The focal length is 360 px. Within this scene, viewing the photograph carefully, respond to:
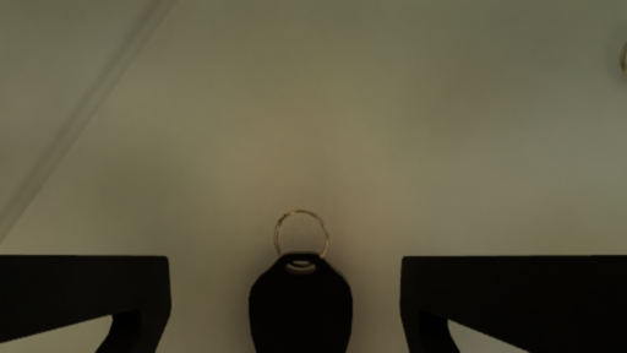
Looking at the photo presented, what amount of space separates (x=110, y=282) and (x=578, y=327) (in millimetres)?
64

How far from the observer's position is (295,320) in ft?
0.375

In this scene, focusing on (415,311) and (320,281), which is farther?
(320,281)

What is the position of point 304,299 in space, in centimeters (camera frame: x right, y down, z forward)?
(-0.3, 3.9, 11.5)

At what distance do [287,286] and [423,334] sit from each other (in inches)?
2.15

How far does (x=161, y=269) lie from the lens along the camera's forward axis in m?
0.080

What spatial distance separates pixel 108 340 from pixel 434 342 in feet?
0.203

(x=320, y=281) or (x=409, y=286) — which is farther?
(x=320, y=281)

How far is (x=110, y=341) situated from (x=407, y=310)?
0.060m

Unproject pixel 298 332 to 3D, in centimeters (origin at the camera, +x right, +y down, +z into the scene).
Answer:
(-0.5, 4.9, 11.4)

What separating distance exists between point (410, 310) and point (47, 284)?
2.52 inches

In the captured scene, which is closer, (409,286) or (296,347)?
(409,286)

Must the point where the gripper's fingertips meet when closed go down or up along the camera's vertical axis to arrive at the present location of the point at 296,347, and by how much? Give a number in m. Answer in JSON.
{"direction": "down", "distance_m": 0.028}

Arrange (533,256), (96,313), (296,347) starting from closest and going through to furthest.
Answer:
(533,256), (96,313), (296,347)

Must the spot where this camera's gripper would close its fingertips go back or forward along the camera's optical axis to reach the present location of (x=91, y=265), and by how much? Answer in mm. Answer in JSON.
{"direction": "back", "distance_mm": 29}

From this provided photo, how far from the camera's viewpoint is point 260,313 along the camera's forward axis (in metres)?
0.114

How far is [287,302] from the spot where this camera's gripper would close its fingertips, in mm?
33

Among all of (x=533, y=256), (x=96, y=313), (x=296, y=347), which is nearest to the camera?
(x=533, y=256)

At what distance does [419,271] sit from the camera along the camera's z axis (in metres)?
0.070

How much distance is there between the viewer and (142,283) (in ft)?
0.234

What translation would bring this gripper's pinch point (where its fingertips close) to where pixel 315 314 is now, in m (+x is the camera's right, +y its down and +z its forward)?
(0.007, 0.018, 0.029)

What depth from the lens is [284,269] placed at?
0.117m

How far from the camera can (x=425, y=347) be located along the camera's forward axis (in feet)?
0.221

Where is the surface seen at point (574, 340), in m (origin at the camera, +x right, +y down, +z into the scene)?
(0.023, 0.014, 0.031)

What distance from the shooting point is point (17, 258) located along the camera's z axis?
0.043 meters

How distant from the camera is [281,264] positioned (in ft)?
0.383
